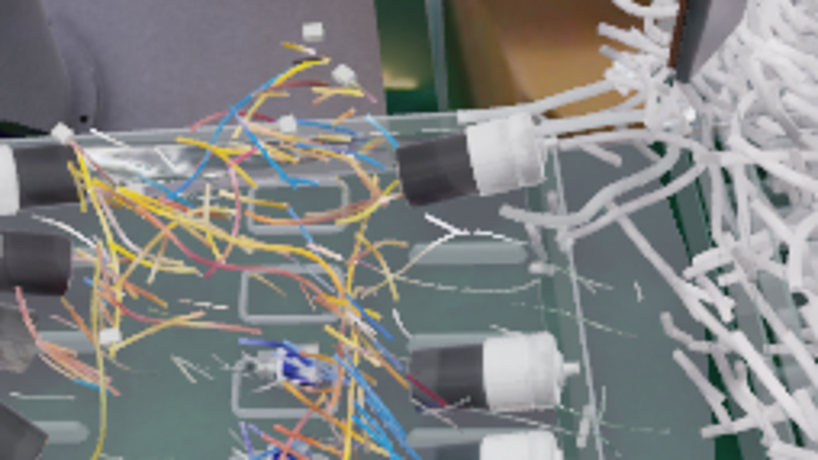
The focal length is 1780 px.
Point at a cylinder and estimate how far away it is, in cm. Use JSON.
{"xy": [452, 377], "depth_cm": 63.7}
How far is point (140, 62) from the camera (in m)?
1.226
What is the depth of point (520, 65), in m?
1.236
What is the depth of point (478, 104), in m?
1.274
